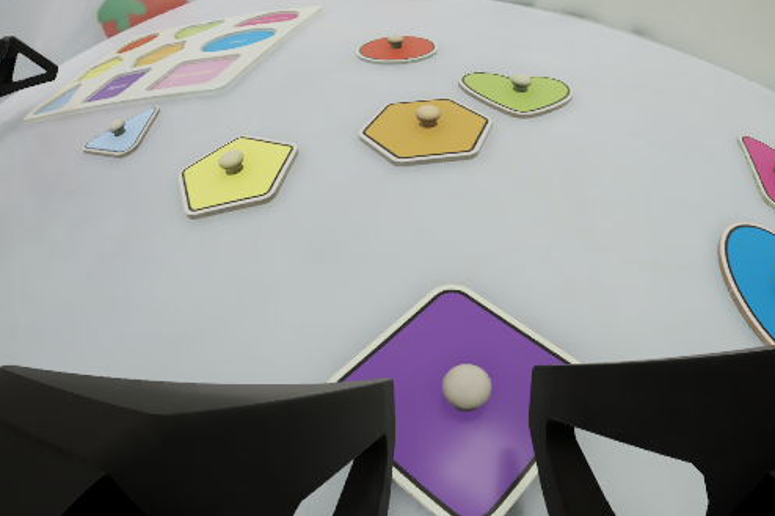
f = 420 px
**Question:** From the jaws, how far left or right is the shape puzzle board @ (182, 71)? Report lengths in metres.
**Answer:** 0.237 metres to the left

**Question:** With respect to the gripper, is the surface at (22, 163) located on the left or on the right?
**Answer:** left

**Question:** how far to strafe and how far to raise or lower to aim at the surface at (341, 32)
Report lengths in metres.
**Answer:** 0.097 metres to the left and 0.211 metres up

**Question:** Estimate how far from the lens the surface at (22, 163) is. Report lengths in metres.
**Answer:** about 0.228 metres

**Question:** With depth held fixed, what translation aligns the gripper with the surface at (716, 247)? Report lengths in metres.
**Answer:** 0.118 metres to the right and 0.027 metres up

**Question:** How far ahead of your fingertips is the shape puzzle board @ (182, 71), counting only the way the gripper faces? Report lengths in metres.
**Answer:** about 0.238 metres

**Question:** Which way in the onboard image, up or down, gets the tool pointing at the shape puzzle board @ (182, 71)?
**Answer:** up

